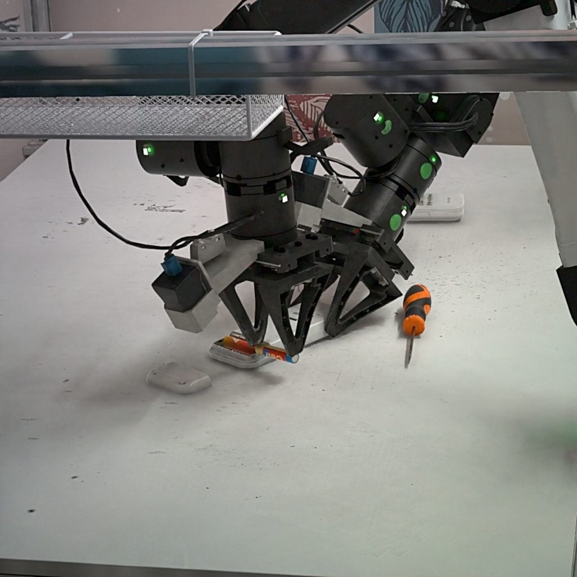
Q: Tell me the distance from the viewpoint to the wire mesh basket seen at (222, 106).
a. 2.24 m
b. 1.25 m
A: b
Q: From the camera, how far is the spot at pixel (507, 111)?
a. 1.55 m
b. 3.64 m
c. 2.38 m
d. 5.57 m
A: c
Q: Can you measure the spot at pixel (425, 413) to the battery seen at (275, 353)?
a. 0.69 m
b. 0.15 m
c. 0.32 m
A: b
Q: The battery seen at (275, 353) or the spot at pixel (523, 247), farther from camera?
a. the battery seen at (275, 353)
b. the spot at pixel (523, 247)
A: b
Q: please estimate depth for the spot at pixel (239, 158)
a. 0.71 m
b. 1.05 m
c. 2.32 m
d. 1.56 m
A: d
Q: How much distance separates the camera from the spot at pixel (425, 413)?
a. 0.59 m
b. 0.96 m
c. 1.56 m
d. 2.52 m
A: c
